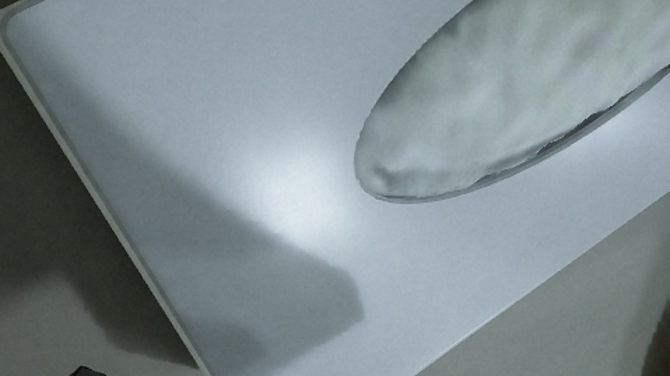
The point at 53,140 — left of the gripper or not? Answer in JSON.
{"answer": true}
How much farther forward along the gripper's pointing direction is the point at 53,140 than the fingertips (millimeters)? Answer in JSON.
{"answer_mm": 69}
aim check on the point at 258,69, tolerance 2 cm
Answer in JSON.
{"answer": false}
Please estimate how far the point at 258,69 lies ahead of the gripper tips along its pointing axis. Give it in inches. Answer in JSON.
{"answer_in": 2}
